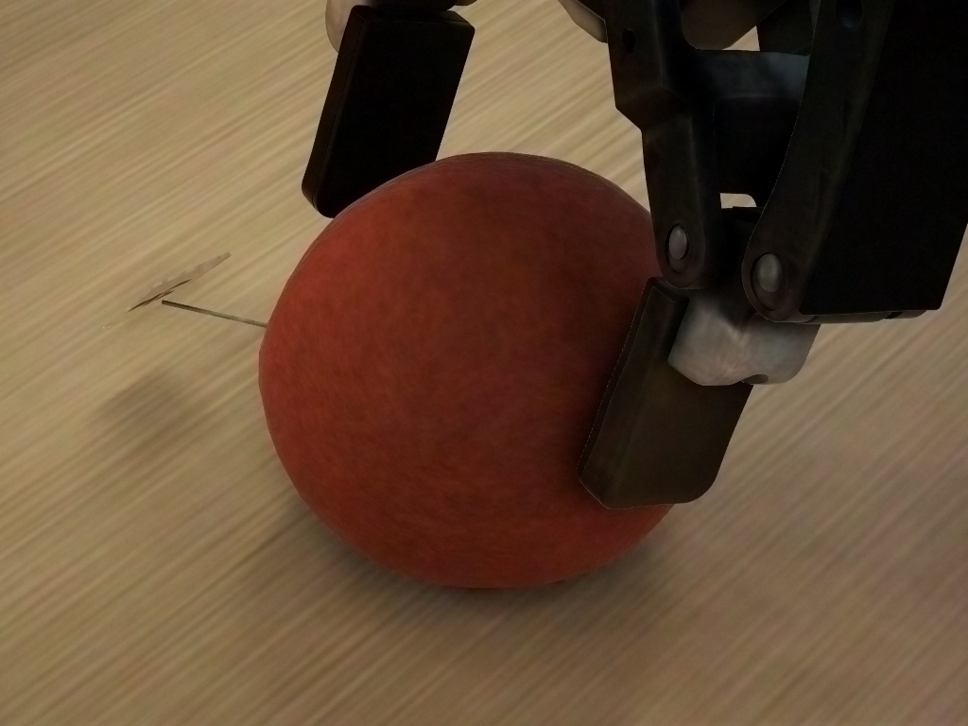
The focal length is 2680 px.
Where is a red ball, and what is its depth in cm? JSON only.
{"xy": [399, 341], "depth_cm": 40.1}
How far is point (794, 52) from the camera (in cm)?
39.1
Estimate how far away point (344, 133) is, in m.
0.453
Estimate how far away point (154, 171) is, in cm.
54.4
